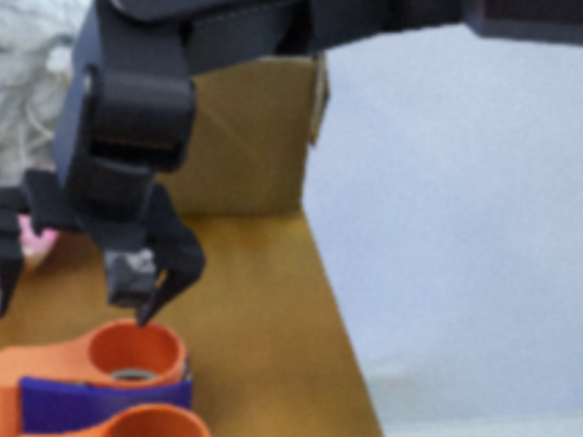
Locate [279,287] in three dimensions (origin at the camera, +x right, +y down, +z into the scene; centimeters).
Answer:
(-1.1, 5.9, 127.8)

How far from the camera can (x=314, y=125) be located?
1353 mm

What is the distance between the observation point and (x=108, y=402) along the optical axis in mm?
1065

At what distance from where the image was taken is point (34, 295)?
124.1cm

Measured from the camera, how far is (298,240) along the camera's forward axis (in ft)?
4.387

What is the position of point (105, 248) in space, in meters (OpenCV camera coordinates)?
(-0.120, 0.020, 0.964)

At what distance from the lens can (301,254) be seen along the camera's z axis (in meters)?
1.321

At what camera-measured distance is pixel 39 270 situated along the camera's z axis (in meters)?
1.269

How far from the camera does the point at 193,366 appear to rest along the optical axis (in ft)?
3.883

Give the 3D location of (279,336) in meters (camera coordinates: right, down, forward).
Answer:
(-0.010, 0.098, 1.224)

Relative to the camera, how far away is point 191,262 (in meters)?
1.028

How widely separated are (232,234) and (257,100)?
0.413ft

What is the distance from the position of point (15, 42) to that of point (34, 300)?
0.719ft

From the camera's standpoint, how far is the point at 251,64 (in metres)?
1.278

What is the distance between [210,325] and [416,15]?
30.8 centimetres

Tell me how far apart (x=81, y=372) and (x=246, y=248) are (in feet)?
0.917

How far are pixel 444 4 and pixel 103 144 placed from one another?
0.303m
